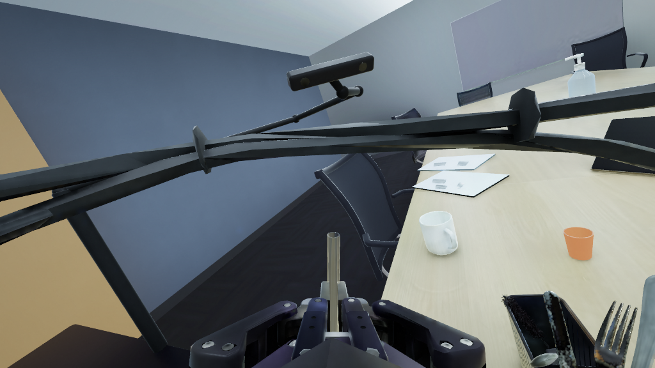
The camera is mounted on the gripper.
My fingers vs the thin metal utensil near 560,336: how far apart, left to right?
right 22.1 cm
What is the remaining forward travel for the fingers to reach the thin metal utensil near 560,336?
4.5 cm
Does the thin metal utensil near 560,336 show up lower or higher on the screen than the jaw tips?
lower
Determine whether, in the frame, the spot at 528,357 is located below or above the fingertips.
below
